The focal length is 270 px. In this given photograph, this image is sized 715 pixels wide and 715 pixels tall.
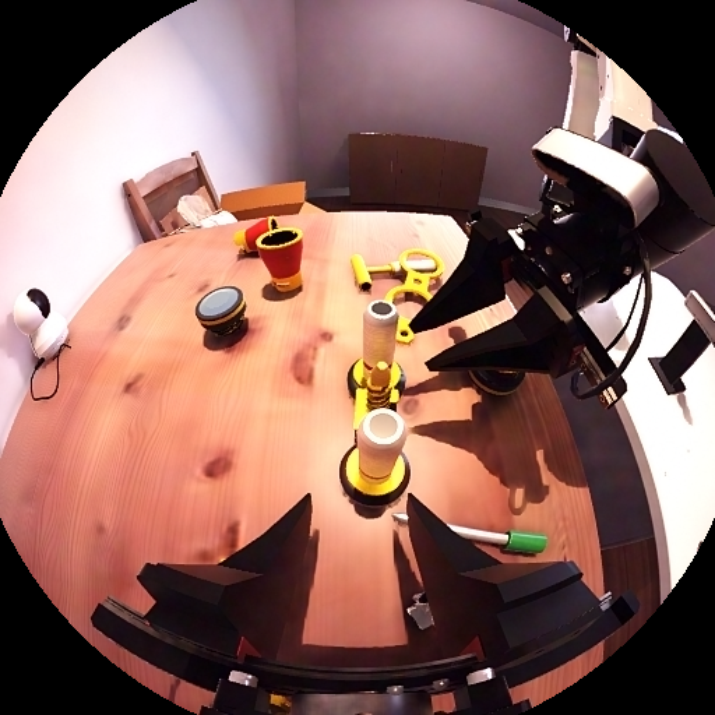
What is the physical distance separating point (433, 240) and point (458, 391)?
0.278 metres

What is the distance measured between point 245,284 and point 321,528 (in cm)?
28.7

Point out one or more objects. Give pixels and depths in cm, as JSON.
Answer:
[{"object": "ring bridge", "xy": [412, 275], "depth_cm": 28.7}, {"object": "round black toy", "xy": [218, 313], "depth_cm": 22.2}, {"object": "yellow toy bracket", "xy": [373, 476], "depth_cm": 13.4}, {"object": "red tapered cylinder", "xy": [278, 257], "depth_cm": 25.4}]

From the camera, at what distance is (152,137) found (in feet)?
1.393

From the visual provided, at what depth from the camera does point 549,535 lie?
0.416 ft

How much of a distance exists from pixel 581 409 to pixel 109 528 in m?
0.668

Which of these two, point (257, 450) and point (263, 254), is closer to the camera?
point (257, 450)

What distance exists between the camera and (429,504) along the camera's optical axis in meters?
0.153

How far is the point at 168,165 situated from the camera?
0.518m

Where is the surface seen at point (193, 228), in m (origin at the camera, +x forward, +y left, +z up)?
(0.523, 0.401, 0.316)

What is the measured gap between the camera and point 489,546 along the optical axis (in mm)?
130

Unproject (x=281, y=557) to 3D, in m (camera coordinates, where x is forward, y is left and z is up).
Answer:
(0.072, 0.026, -0.068)

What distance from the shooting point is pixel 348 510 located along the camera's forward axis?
152mm

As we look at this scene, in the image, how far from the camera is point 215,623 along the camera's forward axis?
0.124 ft

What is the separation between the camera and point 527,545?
0.116 metres

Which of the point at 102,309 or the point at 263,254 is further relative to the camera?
the point at 102,309

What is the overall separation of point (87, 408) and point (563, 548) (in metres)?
0.461

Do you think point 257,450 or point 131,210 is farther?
point 131,210
